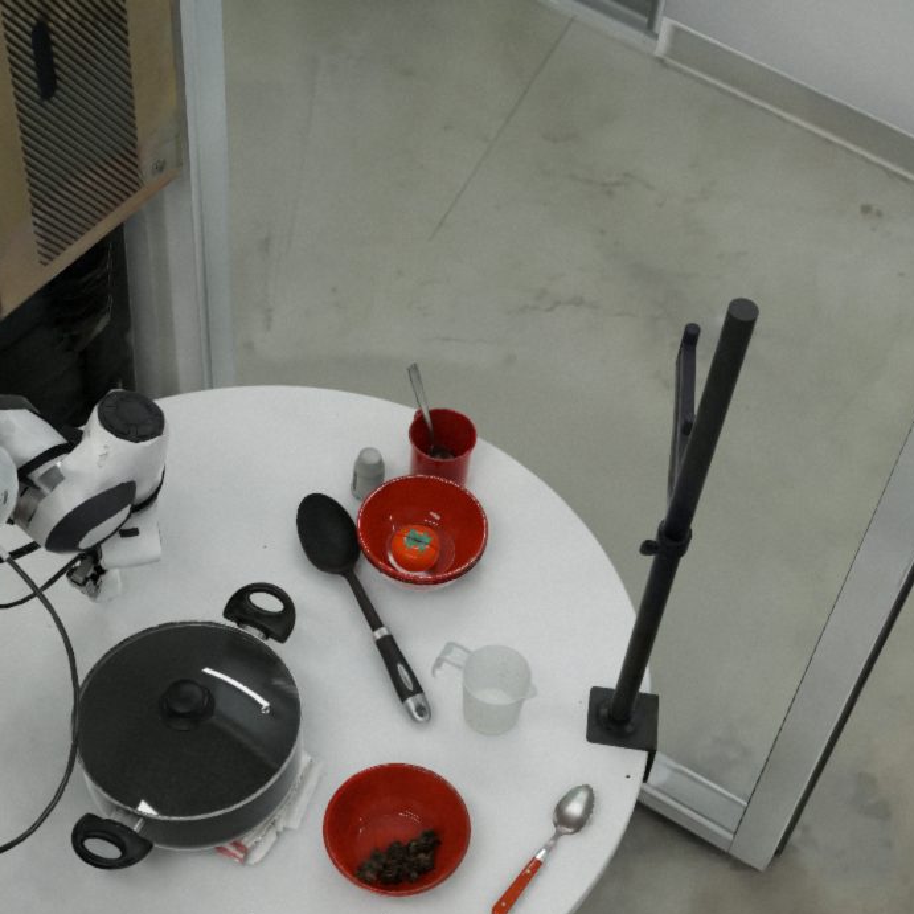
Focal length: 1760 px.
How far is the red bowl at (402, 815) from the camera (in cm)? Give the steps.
Actual size ≈ 16.2 cm
Edges: (322, 830), (470, 830)
Size in pixels = 470 - 322 = 148 px
Distance = focal length × actual size / size in pixels = 1760 × 16.2 / 148 = 192.6 cm
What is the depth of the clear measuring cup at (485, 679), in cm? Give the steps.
Actual size ≈ 12.0 cm
Edges: (447, 641), (519, 714)
Size in pixels = √((519 - 447)² + (714 - 641)²) = 103 px
Distance = focal length × actual size / size in pixels = 1760 × 12.0 / 103 = 205.0 cm
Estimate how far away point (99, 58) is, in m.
2.019
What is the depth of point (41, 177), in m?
2.036
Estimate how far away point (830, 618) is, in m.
2.321
